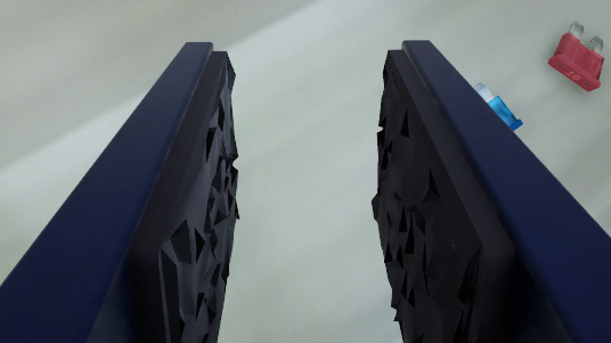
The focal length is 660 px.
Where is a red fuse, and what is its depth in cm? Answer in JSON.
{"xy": [579, 64], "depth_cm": 22.2}
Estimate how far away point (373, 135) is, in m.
0.204
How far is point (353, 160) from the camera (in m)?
0.202
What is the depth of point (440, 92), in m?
0.067
